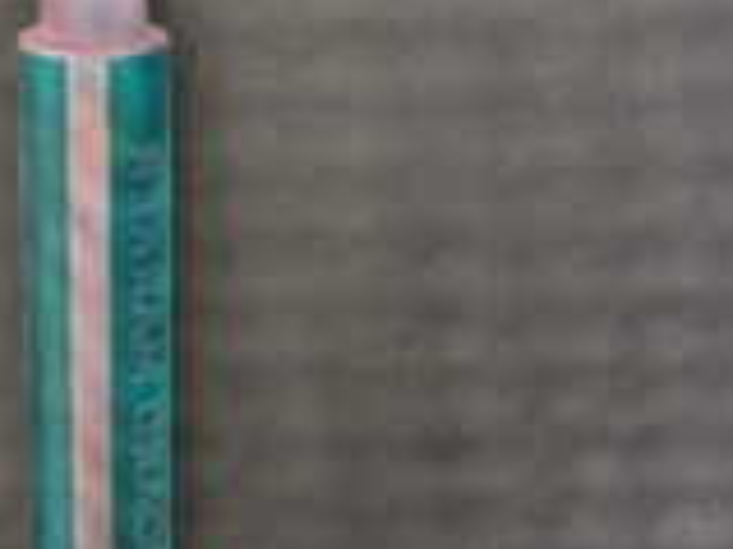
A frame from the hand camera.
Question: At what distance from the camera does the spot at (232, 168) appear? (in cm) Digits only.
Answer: 20.9

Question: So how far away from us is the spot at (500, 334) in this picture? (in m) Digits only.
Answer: 0.219

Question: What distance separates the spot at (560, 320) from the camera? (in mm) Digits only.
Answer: 220

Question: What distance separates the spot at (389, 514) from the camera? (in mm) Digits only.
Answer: 225

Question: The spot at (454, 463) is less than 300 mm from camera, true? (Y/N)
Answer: Y.

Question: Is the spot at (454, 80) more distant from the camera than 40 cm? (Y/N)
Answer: N.

